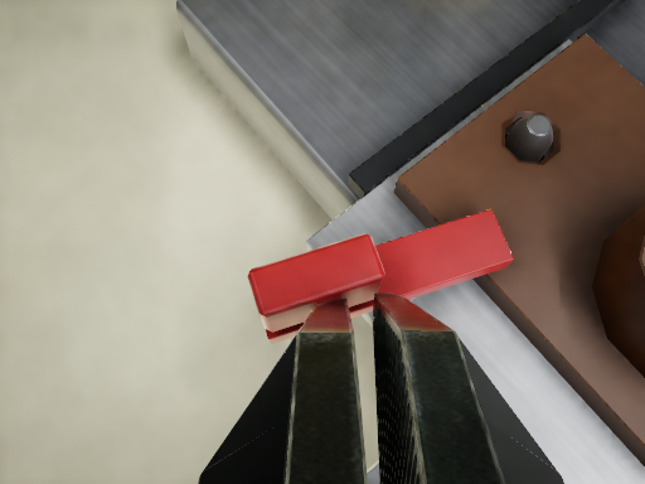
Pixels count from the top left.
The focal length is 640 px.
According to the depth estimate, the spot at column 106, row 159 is 16.3 cm from the camera.
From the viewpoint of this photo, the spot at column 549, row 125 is 12.0 cm away.
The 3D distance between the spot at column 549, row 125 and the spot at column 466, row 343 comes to 4.4 cm.
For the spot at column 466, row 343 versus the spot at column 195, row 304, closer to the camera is the spot at column 466, row 343.
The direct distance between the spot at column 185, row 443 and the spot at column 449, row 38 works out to 10.9 cm.
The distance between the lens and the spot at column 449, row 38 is 14.7 cm.
